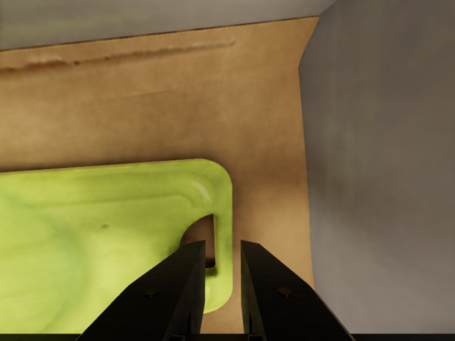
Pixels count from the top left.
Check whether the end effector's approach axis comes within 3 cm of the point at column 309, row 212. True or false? false
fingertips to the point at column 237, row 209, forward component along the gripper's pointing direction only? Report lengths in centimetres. 1 cm
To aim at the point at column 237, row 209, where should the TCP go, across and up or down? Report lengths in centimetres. 1 cm to the right, 2 cm up
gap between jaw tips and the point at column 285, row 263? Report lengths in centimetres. 4 cm
